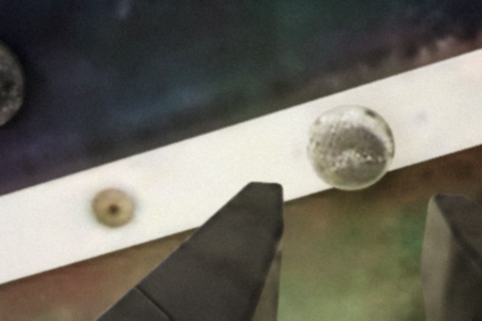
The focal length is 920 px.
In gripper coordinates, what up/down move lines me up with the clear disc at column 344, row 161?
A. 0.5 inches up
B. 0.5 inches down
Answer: B. 0.5 inches down
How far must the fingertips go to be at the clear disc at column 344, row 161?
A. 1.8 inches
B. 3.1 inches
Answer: A. 1.8 inches
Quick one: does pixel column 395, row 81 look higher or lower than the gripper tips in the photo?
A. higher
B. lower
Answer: A. higher
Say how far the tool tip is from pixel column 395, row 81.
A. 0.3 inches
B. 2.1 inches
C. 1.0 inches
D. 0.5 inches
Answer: B. 2.1 inches
